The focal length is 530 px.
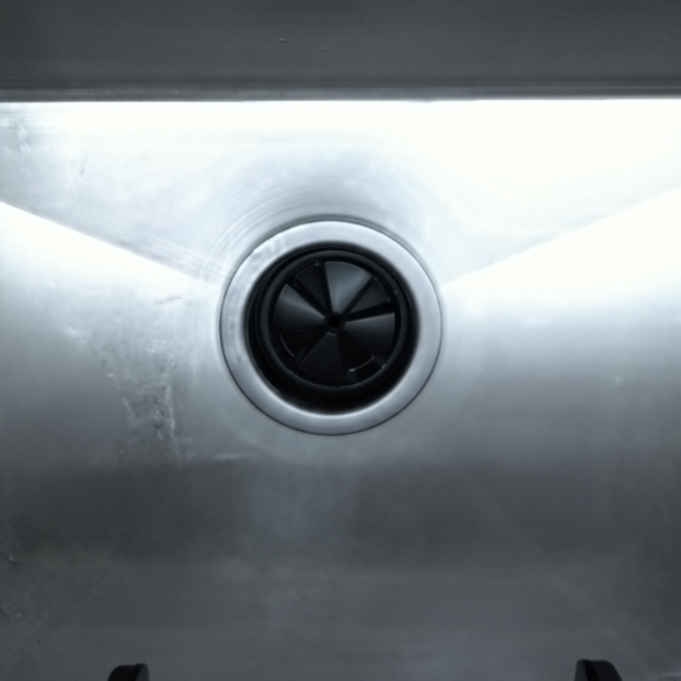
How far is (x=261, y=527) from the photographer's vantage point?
11.72 inches

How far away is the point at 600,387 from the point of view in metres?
0.275

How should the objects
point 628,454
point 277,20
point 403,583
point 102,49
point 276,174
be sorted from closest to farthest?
point 277,20
point 102,49
point 276,174
point 628,454
point 403,583

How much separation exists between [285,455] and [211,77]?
0.610 ft

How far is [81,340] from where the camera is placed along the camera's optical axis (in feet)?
0.882

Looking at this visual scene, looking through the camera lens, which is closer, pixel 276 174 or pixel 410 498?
pixel 276 174

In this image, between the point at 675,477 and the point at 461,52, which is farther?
the point at 675,477

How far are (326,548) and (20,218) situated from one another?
23.3 cm

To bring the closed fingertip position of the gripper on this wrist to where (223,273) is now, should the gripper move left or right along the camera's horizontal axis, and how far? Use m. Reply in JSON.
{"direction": "left", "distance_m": 0.063}

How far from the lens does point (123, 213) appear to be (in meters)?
0.252

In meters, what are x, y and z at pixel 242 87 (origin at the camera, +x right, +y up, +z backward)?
(-0.042, 0.110, -0.229)

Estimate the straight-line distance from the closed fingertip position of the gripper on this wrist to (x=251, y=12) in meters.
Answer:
0.169

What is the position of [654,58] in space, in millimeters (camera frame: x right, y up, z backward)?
(115, 104, -195)

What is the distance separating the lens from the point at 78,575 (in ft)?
0.997

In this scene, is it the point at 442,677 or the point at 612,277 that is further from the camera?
the point at 442,677

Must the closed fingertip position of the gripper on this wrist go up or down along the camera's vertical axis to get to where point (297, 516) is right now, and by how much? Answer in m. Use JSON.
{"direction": "down", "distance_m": 0.027}

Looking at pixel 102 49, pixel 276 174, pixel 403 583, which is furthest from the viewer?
pixel 403 583

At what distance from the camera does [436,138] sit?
0.241 metres

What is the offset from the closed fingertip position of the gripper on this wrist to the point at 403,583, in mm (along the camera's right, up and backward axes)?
(31, -69, -180)

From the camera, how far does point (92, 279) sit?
26.1cm

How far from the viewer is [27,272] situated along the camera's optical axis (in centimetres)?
25.9

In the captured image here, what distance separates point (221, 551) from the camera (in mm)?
301

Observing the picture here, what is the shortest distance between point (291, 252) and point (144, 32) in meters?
0.115

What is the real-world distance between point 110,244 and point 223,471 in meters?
0.132

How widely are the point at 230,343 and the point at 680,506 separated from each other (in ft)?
0.851

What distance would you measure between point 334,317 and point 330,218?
0.152 meters

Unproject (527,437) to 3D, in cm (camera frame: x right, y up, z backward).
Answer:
(10.0, -5.2, -28.4)
